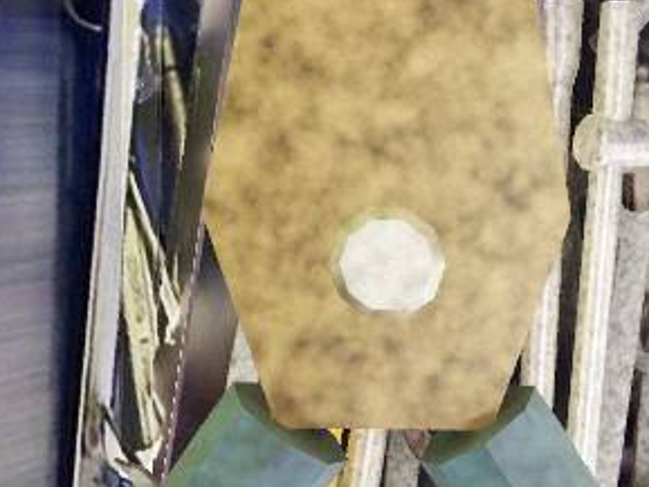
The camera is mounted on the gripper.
**Question:** The pliers seen at (x=412, y=46) vs point (x=629, y=432): is the first one nearer the camera?
**Answer:** Yes.

**Question:** Depth reading at point (x=295, y=474)? Use inches.
**Answer:** 2.9 inches.

**Question:** am i right that point (x=28, y=7) is further from camera than point (x=277, y=61)
**Answer:** Yes.

**Question:** Estimate the camera's range to point (x=537, y=182). Use inches.
**Answer:** 2.9 inches.

**Question:** Compute the depth of point (x=12, y=189) in camera coordinates. Use inches.
**Answer:** 12.4 inches.

